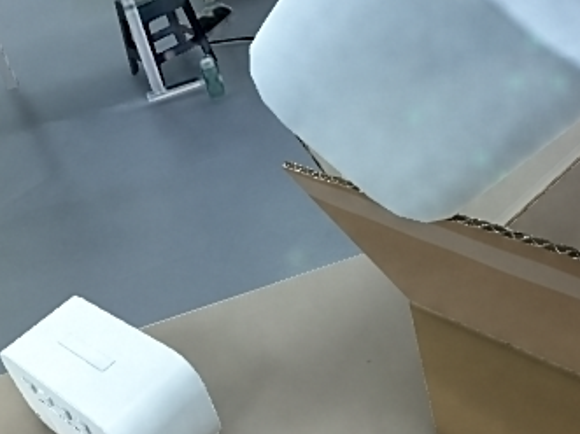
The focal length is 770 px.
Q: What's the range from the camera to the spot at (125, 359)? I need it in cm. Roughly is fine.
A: Maybe 44 cm.
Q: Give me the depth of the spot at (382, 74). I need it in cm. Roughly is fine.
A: 17 cm from the camera.
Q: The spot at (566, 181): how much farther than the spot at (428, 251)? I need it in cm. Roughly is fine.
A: 16 cm more distance.
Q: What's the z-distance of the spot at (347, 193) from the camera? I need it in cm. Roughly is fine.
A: It's roughly 27 cm from the lens.
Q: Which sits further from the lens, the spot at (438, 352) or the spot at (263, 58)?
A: The spot at (438, 352) is the farther one.
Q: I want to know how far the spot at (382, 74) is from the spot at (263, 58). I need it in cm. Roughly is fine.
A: It's about 3 cm.
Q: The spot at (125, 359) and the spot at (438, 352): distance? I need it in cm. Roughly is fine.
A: I get 18 cm.
